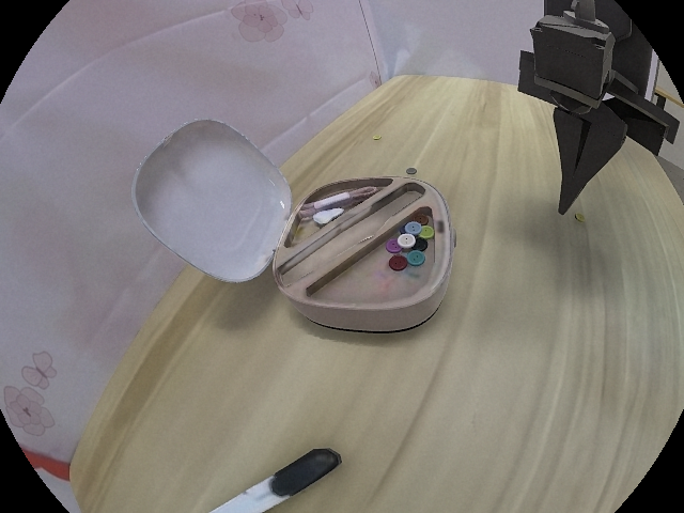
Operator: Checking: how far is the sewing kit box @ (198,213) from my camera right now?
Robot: Approximately 156 mm.
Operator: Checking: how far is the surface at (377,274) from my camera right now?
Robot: Approximately 153 mm.
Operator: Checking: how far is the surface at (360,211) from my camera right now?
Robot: Approximately 178 mm.
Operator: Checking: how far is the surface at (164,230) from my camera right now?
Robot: Approximately 132 mm.
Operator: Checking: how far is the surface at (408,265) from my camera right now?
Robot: Approximately 151 mm.
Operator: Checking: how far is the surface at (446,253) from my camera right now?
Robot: Approximately 139 mm.
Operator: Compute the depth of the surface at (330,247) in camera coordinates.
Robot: The camera is 175 mm from the surface at (330,247).
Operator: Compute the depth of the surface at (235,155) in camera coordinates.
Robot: About 190 mm from the camera.
